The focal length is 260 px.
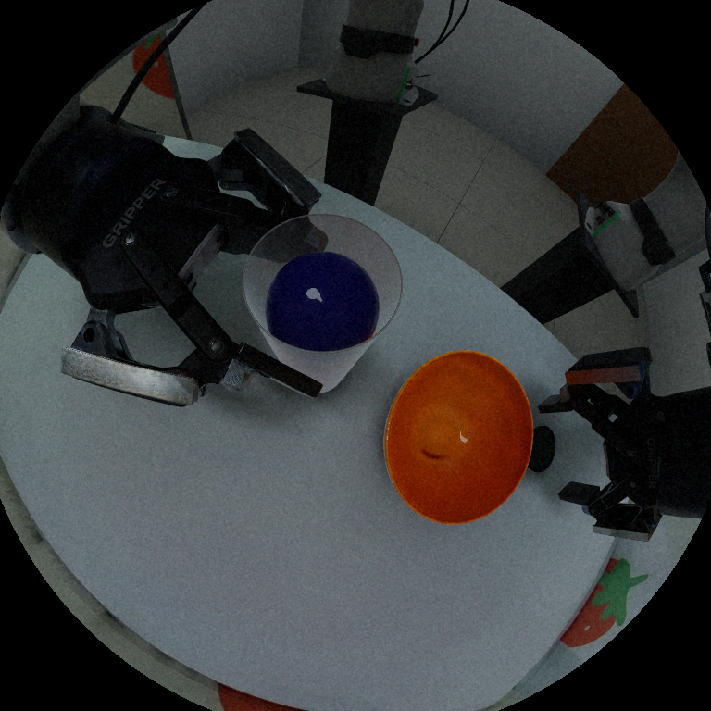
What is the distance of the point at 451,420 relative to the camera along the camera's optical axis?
0.200 metres

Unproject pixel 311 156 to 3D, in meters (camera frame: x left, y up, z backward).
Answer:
(0.250, 1.130, -1.193)

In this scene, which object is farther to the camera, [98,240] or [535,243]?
[535,243]

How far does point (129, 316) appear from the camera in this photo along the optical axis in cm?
18.1

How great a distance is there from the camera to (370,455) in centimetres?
18.9

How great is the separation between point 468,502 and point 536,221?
2.009 metres

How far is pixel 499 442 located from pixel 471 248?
127.3cm

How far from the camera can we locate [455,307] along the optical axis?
0.756 feet

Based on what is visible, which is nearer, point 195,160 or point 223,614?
point 195,160

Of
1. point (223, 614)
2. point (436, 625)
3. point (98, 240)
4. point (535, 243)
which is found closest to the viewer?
point (98, 240)

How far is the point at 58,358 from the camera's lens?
15.4cm

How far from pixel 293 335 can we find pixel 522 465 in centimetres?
18.0

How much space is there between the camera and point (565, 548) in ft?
0.618

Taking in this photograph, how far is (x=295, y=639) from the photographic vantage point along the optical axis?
0.135 meters

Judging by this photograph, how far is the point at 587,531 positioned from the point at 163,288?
47.5 centimetres

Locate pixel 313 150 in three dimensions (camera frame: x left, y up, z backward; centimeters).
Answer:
(24.7, 120.4, -121.1)

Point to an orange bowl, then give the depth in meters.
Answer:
[466,472], 0.180 meters

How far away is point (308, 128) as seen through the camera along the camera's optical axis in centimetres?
127.4
